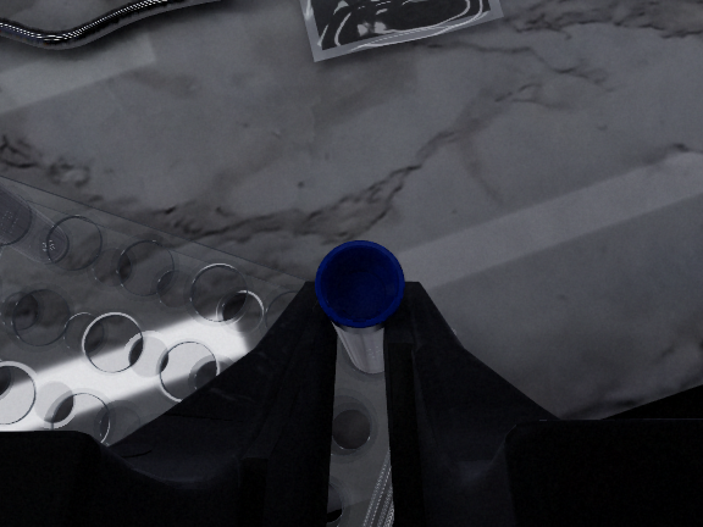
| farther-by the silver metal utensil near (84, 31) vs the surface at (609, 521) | 20.8cm |
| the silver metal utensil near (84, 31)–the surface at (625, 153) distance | 15.8cm |
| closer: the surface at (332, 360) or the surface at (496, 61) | The surface at (332, 360) |
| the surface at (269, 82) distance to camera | 24.5cm |
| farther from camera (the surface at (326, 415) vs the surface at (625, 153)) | The surface at (625, 153) |
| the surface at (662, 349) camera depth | 22.0cm |
